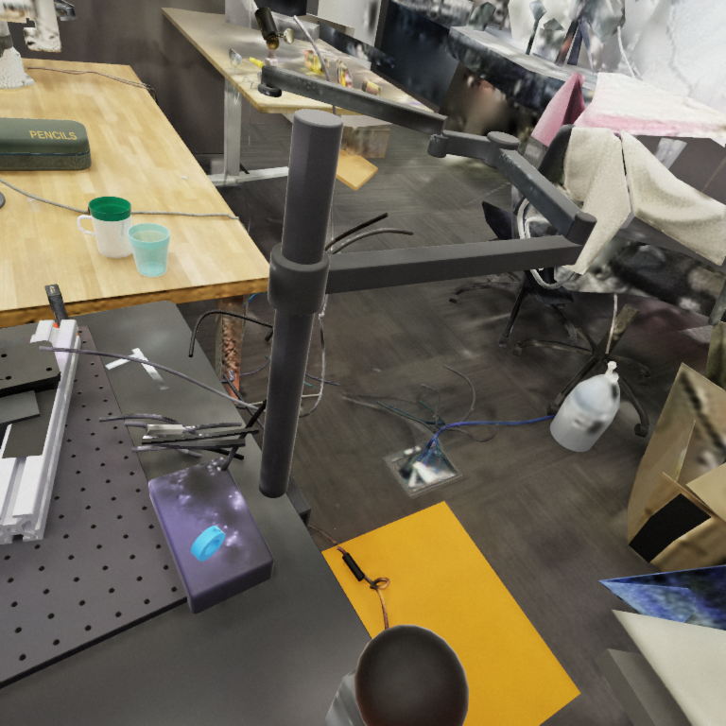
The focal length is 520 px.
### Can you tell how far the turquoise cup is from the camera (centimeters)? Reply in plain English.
Estimated at 98.8 centimeters.

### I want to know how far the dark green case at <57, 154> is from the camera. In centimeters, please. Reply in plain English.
125.2 centimeters.

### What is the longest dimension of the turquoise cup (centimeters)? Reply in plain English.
It measures roughly 10.5 centimeters.

